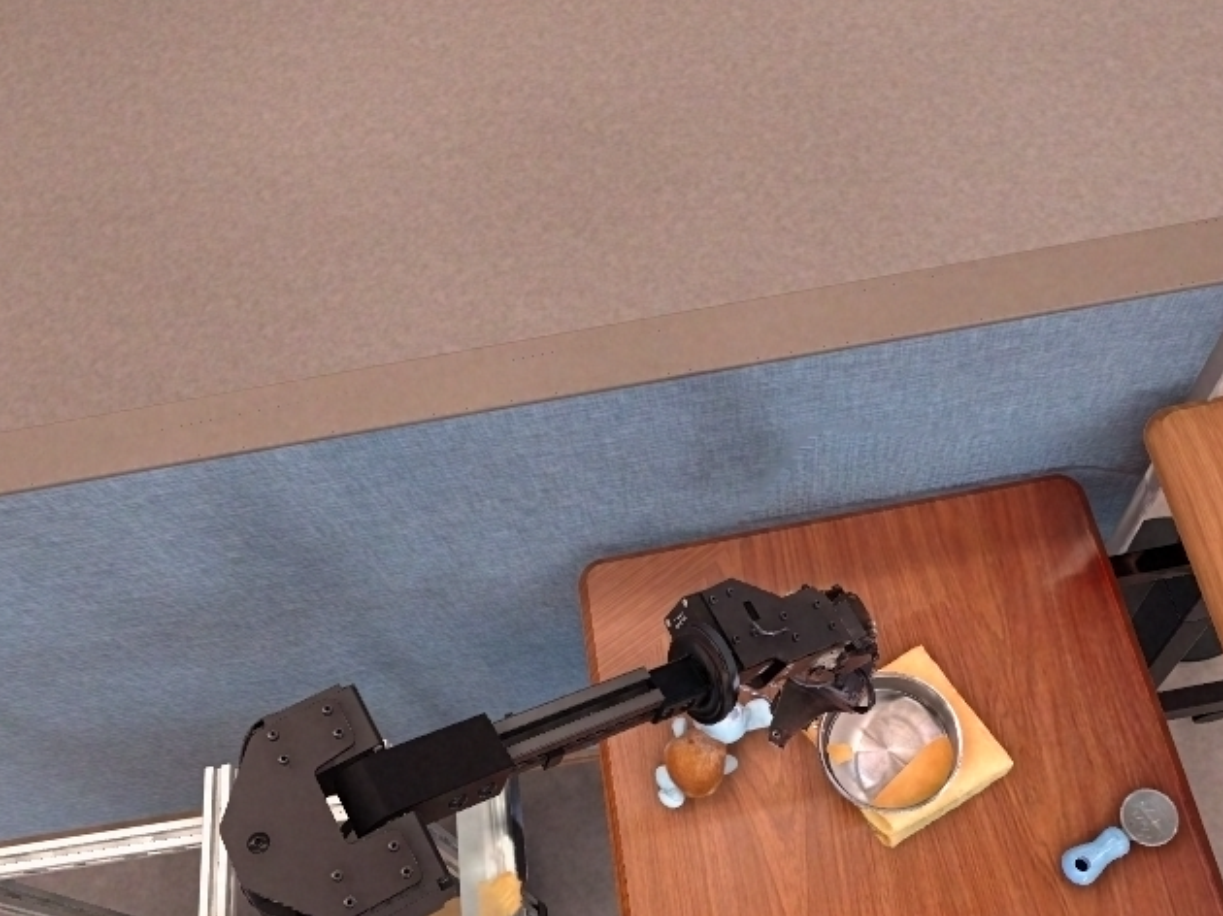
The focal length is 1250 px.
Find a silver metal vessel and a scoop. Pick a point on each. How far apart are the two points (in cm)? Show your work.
Silver metal vessel: at (901, 695), depth ≈ 89.6 cm
Scoop: at (1150, 817), depth ≈ 84.4 cm
Gap across the image ≈ 17.4 cm
Depth gap = 89.6 − 84.4 = 5.2 cm
Distance = √(gap across the image² + depth gap²) = √(17.4² + 5.2²) = 18.2 cm
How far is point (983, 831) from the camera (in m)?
0.856
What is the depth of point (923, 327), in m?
0.770
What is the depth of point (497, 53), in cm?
209.3
